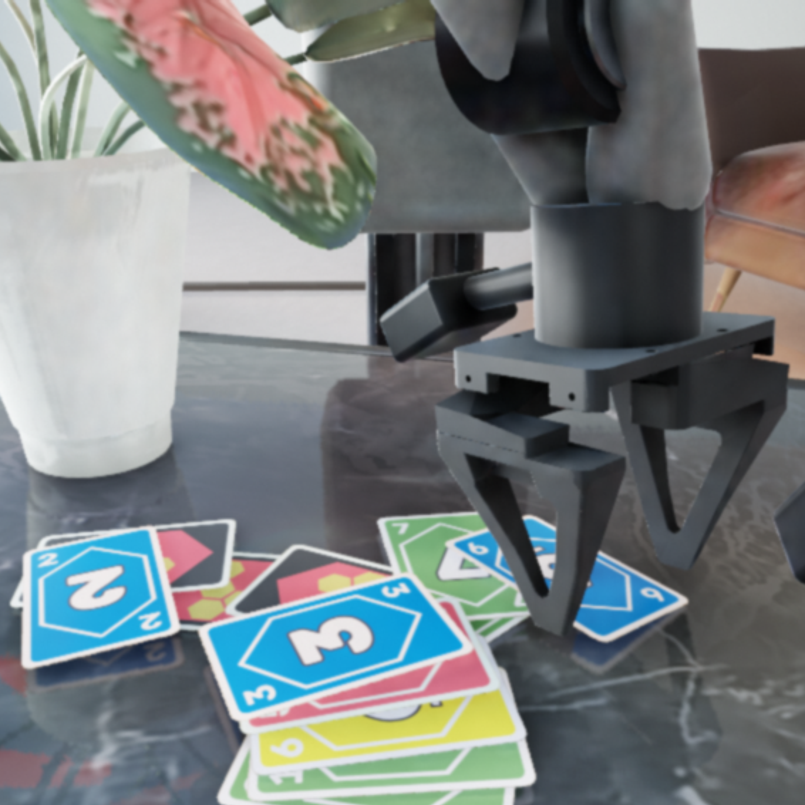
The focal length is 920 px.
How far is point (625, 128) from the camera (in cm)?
26.7
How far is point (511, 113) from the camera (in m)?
0.275
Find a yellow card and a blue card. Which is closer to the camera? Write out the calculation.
Yellow card: at (359, 738), depth ≈ 28.9 cm
Blue card: at (121, 588), depth ≈ 36.6 cm
Compare the depths: 28.9 < 36.6
Answer: yellow card
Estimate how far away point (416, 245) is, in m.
0.780
